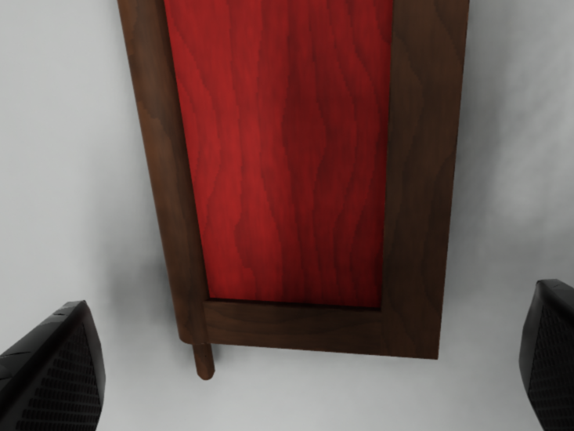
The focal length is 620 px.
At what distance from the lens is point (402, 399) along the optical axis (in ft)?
0.624

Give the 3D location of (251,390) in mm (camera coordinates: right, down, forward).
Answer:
(-10, 51, 182)

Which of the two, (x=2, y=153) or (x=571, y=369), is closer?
(x=571, y=369)

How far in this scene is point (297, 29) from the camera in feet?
0.413

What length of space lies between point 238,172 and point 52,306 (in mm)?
65

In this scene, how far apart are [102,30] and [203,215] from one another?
47 mm

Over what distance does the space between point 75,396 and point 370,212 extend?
0.072 meters

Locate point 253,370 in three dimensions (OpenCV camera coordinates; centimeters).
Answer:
(-1.0, 4.5, 17.9)

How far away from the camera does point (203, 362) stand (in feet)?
0.543

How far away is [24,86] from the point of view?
14.0cm

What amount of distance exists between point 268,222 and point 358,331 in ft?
0.114

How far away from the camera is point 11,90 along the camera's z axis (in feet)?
0.459

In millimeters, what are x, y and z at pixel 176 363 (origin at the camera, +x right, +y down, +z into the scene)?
(-31, 42, 175)

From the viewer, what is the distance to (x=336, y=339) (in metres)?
0.154

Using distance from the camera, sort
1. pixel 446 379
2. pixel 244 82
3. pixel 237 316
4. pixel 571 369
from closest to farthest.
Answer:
1. pixel 571 369
2. pixel 244 82
3. pixel 237 316
4. pixel 446 379

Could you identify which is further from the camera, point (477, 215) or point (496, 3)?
point (477, 215)

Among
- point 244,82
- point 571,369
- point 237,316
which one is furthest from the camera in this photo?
point 237,316

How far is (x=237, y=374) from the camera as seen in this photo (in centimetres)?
17.9

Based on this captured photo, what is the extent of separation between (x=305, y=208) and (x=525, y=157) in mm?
63

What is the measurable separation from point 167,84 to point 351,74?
0.129 ft

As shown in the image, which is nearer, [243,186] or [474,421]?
[243,186]

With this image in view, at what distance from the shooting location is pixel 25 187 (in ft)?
0.490

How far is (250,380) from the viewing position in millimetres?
180
